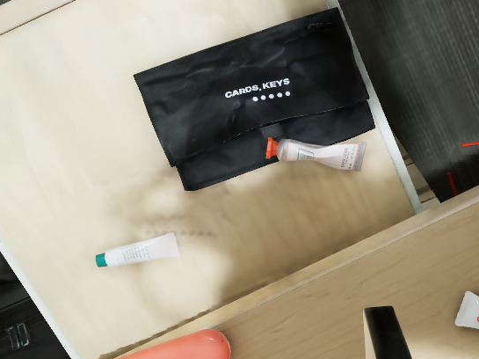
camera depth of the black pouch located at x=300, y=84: 539 mm.
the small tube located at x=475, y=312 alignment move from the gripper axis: Right 98 mm, then down 141 mm.
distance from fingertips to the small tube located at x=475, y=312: 388 mm.
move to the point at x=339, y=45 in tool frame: Left 8 mm, then up 65 mm, then forward 391 mm.
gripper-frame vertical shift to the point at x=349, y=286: Down 120 mm.
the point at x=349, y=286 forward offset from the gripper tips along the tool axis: 354 mm.
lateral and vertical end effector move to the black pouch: Left 39 mm, then up 35 mm.
